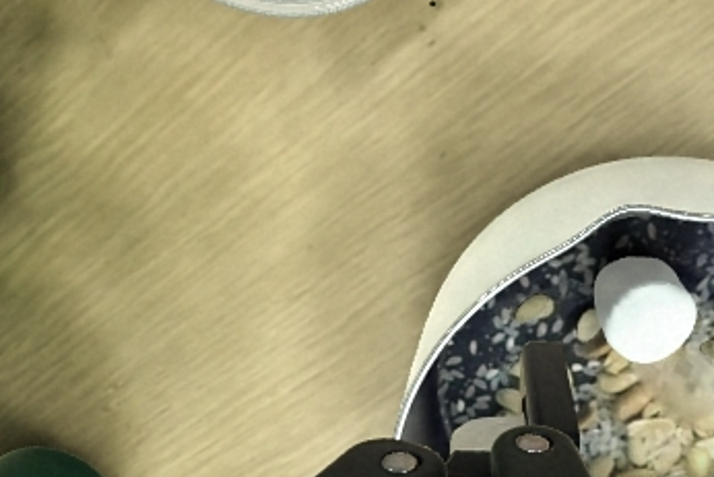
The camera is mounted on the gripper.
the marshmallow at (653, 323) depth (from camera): 267 millimeters
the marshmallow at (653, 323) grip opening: 27 millimeters
